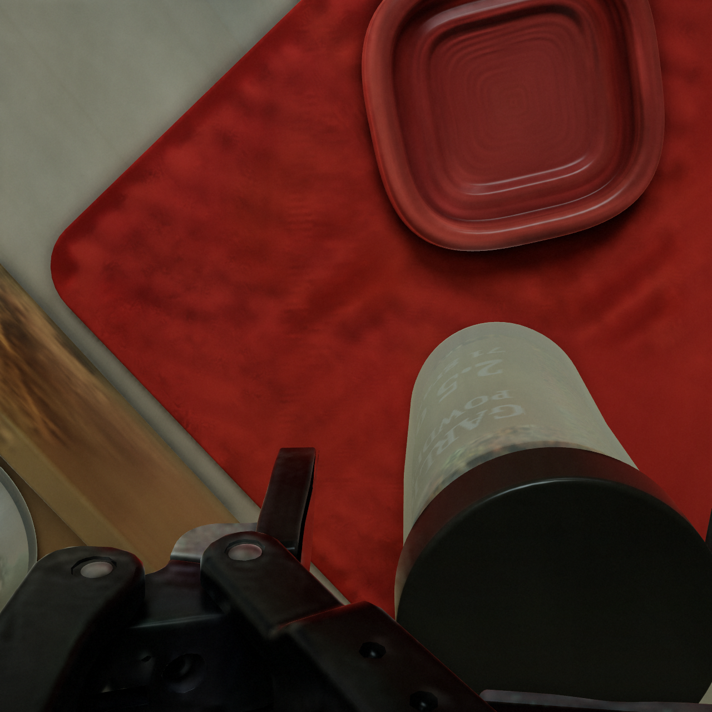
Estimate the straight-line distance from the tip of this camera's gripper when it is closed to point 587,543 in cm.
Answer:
4.6

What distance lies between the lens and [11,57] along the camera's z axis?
0.21 m

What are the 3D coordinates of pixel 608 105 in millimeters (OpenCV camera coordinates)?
(59, -59, 201)

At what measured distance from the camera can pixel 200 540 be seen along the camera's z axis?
0.417 ft

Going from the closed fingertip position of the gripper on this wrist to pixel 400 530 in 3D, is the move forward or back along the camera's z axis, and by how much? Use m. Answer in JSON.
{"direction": "forward", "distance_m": 0.068}

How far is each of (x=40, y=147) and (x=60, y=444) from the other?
7.8 cm

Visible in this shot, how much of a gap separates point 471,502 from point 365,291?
105mm

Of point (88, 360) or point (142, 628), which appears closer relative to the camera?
point (142, 628)

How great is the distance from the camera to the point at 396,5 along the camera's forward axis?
0.19 meters

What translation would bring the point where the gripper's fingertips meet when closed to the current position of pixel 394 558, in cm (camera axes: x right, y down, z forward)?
(-1.8, 3.0, 7.0)

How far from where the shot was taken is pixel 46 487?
0.18 meters

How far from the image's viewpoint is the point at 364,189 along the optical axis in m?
0.21

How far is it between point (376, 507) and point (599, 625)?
113 mm

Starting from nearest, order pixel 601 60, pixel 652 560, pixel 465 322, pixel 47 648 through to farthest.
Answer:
1. pixel 47 648
2. pixel 652 560
3. pixel 601 60
4. pixel 465 322

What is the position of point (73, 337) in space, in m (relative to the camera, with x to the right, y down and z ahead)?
(-0.075, -0.005, 0.228)

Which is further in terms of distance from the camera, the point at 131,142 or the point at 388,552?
the point at 388,552

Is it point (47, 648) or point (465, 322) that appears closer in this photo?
point (47, 648)

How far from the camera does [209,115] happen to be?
210 millimetres

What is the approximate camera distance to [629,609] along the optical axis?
4.98 inches

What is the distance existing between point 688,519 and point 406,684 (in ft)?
0.57

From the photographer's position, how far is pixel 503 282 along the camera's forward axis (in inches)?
8.64

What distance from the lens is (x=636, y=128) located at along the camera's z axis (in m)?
0.20

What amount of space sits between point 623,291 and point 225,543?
0.14 meters

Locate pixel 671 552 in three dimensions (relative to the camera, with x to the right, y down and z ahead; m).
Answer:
(0.046, 0.028, 0.124)

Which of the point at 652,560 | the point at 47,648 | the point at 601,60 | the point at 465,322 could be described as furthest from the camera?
the point at 465,322

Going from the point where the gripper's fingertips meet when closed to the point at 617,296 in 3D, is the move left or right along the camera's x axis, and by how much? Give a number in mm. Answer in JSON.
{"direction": "right", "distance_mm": 38}

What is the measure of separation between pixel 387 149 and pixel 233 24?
0.05 meters
